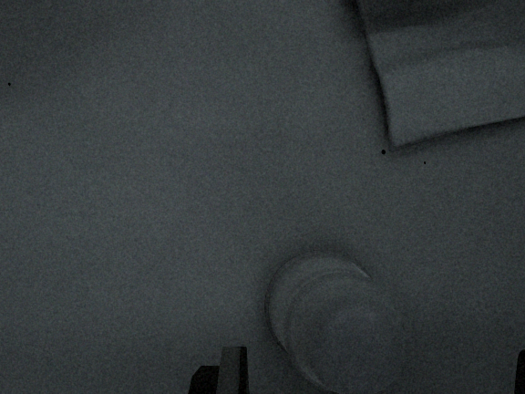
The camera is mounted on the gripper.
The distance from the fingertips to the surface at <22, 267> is fifteen centimetres.
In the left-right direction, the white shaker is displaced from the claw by one centimetre to the left.
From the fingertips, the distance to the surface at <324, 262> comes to six centimetres.
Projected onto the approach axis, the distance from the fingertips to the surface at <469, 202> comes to eight centimetres.
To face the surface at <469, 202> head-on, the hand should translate five centimetres to the right and three centimetres up.
